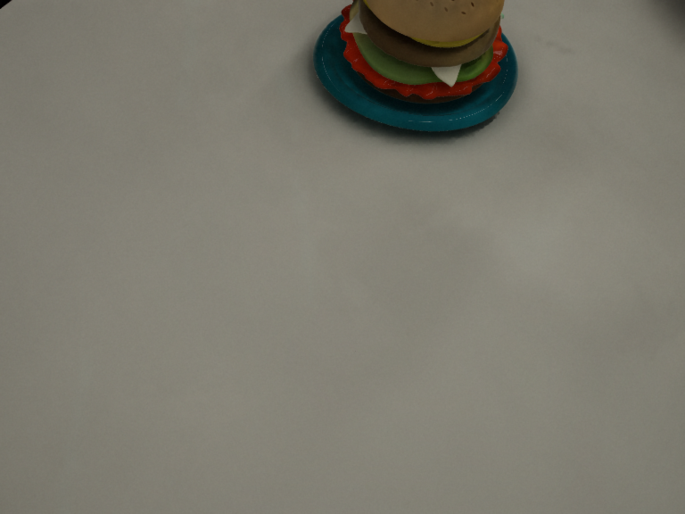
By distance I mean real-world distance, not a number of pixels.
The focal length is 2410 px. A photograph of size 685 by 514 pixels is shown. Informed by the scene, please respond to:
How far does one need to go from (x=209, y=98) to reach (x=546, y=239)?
176mm

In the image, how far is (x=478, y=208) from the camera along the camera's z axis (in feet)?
3.631

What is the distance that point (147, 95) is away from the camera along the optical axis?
1.140 meters

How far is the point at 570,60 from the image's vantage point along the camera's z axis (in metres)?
1.185

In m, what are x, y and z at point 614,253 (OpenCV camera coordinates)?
(0.124, -0.001, 1.094)

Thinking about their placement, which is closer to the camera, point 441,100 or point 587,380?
point 587,380

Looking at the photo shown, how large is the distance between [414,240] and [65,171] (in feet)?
0.533

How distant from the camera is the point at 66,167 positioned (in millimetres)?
1101

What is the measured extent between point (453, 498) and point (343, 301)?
116 mm

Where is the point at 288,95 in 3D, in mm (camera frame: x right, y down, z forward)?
(-26, -77, 1149)

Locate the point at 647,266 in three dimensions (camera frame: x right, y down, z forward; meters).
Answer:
(0.138, 0.004, 1.090)

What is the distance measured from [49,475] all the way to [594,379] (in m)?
0.239

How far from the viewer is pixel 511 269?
1.081m

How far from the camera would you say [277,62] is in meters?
1.164

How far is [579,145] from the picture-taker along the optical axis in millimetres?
1142

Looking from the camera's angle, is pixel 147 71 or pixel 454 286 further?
pixel 147 71

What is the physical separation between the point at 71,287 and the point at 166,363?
59mm

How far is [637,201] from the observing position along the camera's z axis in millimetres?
1119

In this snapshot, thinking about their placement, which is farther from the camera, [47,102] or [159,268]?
[47,102]

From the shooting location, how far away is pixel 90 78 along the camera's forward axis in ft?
3.755

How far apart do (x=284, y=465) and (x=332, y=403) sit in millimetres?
40
